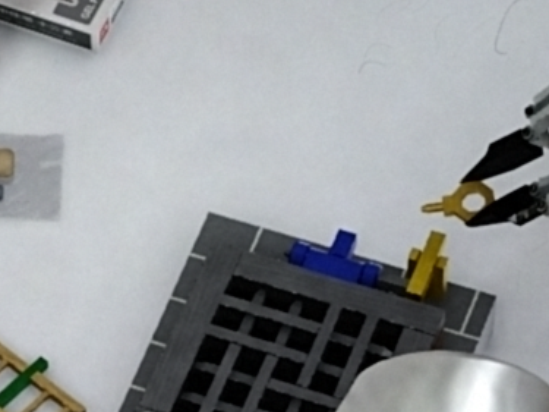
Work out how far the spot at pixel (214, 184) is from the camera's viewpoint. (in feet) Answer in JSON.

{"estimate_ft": 9.9}

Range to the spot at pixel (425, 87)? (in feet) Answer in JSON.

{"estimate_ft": 10.1}

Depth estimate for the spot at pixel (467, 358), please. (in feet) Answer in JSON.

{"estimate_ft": 6.9}

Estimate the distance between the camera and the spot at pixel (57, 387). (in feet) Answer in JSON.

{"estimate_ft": 9.6}

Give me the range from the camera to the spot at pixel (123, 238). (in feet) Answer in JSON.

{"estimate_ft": 9.8}

